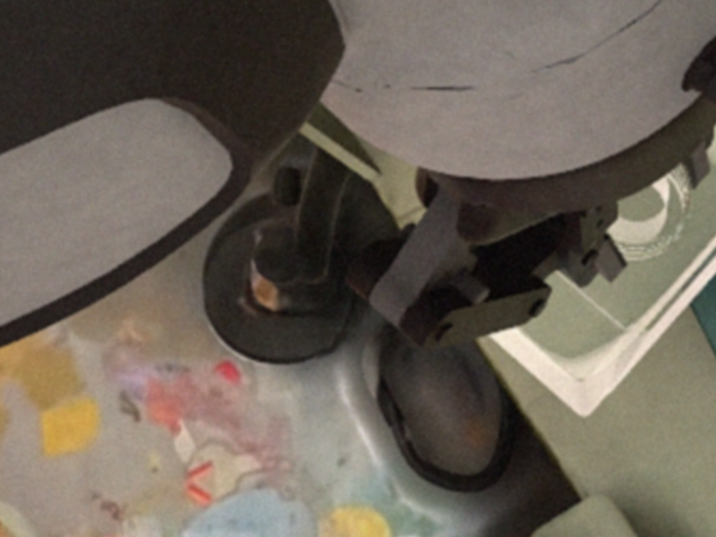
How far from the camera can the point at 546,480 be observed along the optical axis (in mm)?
788

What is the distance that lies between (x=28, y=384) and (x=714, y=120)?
1.961ft

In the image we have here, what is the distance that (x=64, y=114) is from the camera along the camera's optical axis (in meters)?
0.161

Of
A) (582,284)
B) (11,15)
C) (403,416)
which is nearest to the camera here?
(11,15)

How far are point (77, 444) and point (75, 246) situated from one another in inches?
26.00

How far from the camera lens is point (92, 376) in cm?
84.4

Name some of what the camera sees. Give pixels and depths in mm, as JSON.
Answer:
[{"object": "black stand", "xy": [250, 280], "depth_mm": 833}]

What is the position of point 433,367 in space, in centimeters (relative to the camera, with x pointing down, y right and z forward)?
(4.9, 3.8, 81.3)

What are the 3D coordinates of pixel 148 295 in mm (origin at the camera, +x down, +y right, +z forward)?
(14, -108, 850)

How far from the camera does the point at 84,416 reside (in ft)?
2.751

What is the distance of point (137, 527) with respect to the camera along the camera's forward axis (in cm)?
81.8

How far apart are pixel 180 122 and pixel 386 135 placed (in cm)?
8.9

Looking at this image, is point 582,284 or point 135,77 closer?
point 135,77

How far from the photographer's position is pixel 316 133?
68.9 centimetres

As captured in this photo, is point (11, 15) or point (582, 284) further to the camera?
point (582, 284)

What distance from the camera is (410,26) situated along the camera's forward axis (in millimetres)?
212

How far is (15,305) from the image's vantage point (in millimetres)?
200

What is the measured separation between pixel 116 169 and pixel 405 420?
24.75 inches
